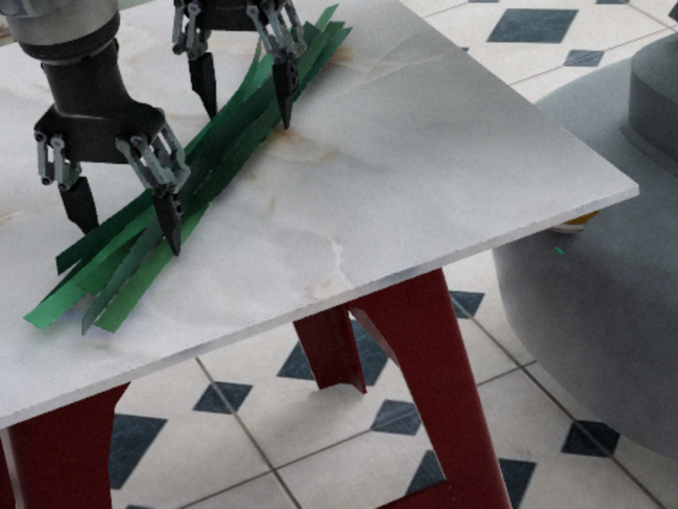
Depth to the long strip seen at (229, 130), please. 1.31 meters
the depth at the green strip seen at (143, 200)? 1.22 meters
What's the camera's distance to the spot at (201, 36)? 1.33 meters
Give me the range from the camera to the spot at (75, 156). 1.14 meters
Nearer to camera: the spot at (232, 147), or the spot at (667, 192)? the spot at (232, 147)
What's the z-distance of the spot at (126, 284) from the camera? 1.15 meters
